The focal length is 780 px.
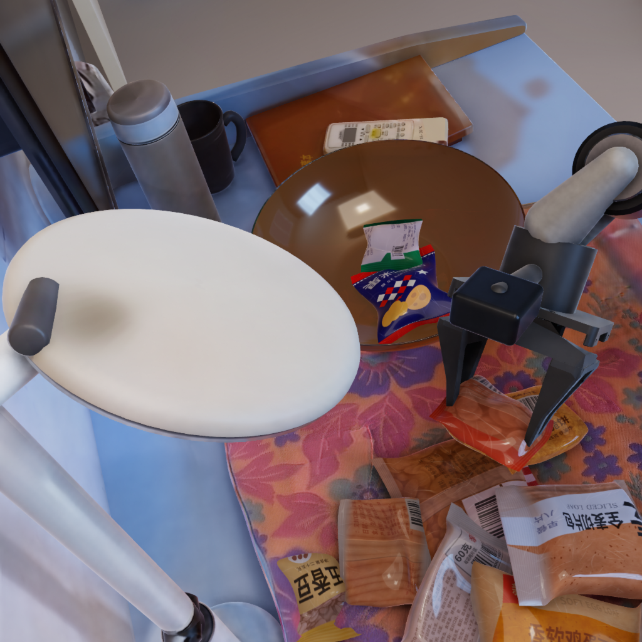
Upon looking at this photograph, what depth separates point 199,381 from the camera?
0.31m

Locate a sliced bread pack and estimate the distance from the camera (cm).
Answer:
(577, 523), 60.9 cm

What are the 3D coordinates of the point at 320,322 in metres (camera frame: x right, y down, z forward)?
(0.000, 0.001, 0.371)

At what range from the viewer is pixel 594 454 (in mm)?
694

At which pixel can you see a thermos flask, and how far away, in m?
(161, 169), 0.836 m

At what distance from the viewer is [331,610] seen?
642 mm

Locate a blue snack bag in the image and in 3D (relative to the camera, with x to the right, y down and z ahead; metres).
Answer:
(401, 296), at (0.081, -0.025, 0.786)

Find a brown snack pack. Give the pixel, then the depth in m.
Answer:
(380, 540), 0.658 m

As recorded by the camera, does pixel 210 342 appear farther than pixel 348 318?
No

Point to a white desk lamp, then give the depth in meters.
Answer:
(281, 362), 0.335 meters

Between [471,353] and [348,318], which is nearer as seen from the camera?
[348,318]

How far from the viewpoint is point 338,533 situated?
26.38 inches

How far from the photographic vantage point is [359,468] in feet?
2.38

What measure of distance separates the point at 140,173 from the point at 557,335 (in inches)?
20.39

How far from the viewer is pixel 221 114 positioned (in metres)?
0.94

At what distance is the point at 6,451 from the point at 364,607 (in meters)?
0.40

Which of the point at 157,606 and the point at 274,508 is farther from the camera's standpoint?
the point at 274,508

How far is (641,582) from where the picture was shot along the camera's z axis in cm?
58.7

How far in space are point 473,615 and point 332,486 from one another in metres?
0.17

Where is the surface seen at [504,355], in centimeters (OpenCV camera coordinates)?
(18.2, 3.4, 77.3)

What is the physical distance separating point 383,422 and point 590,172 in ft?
1.15

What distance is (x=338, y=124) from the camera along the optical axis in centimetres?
97.2
